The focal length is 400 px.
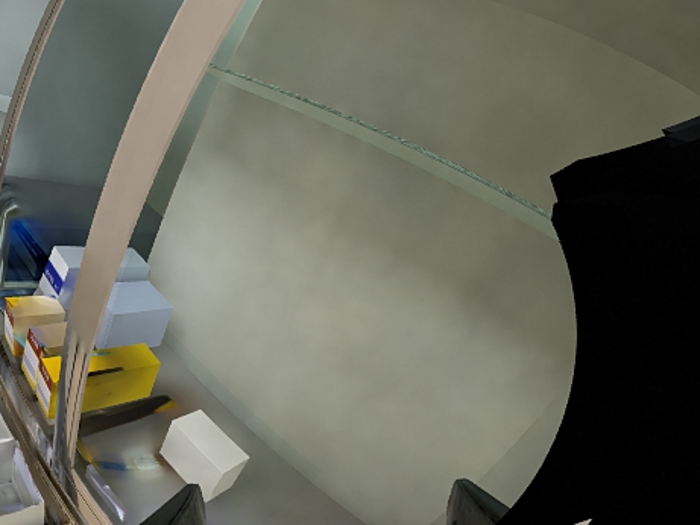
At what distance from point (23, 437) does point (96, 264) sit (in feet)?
1.38

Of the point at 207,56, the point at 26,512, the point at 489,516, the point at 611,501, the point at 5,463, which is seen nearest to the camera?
the point at 611,501

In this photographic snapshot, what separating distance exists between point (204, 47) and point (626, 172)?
30.4 cm

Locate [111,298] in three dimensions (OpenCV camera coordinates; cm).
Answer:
(-44.1, 7.4, 64.4)

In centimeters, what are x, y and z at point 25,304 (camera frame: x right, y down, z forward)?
(-52.7, 8.1, 49.3)

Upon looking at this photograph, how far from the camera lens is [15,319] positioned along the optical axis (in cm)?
45.9

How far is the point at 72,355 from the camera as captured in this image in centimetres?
34.0

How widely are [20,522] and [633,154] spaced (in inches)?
24.33

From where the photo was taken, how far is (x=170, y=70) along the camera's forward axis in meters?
0.26

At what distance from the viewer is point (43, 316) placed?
0.51 metres

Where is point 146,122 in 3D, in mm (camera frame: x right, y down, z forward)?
(-163, -112, 275)

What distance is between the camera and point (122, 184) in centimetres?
28.9

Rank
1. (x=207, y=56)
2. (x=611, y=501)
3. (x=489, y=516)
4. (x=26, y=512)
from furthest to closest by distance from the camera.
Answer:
(x=26, y=512) → (x=207, y=56) → (x=489, y=516) → (x=611, y=501)

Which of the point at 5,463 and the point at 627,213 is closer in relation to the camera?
the point at 627,213

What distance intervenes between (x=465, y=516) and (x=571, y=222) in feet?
0.33

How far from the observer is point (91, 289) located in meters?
0.31

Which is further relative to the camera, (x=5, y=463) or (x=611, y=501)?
(x=5, y=463)

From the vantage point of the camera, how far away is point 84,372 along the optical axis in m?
0.33

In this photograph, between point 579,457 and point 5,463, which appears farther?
point 5,463

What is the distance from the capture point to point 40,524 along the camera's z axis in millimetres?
343

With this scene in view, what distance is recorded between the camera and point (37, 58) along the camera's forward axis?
402 millimetres

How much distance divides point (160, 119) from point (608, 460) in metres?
0.32
